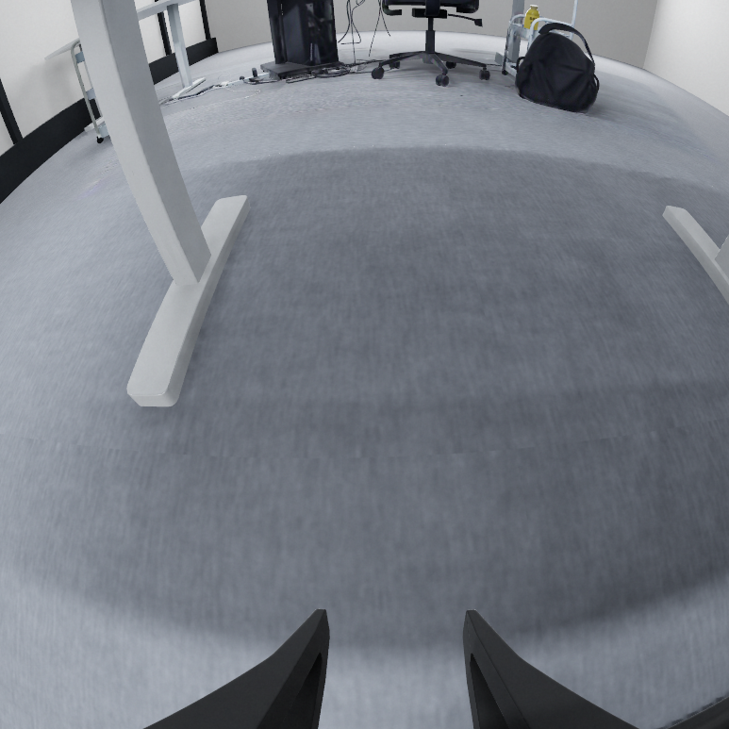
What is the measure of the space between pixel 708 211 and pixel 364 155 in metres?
1.198

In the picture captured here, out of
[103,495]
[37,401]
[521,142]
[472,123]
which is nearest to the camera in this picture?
[103,495]

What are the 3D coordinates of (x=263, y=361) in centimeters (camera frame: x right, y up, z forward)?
(-16.2, 0.4, 59.8)

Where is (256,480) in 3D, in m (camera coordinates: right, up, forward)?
(-0.146, -0.155, 0.483)

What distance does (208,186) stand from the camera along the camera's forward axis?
100.3cm

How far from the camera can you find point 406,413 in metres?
0.525

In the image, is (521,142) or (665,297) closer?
(665,297)

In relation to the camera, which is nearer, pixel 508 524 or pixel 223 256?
pixel 508 524

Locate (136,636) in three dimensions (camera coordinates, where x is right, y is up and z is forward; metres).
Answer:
(-0.312, -0.357, 0.354)

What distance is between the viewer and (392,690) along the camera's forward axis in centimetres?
31.7

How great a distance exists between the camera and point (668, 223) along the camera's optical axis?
2.579 ft

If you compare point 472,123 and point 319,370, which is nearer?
point 319,370

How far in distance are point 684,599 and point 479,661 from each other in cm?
51.3

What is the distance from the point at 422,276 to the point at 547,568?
1.723ft

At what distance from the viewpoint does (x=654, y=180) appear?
94.9cm

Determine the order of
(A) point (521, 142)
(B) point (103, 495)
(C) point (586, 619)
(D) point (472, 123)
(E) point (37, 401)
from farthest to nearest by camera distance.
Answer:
(D) point (472, 123), (A) point (521, 142), (E) point (37, 401), (B) point (103, 495), (C) point (586, 619)

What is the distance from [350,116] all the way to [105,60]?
1153 mm

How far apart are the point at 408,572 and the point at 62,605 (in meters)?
0.525

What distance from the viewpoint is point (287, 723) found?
0.073 meters

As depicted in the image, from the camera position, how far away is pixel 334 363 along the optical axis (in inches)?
23.02

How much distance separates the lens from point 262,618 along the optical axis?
37.6 cm

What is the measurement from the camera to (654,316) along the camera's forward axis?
1.945 feet

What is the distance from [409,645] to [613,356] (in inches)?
21.27
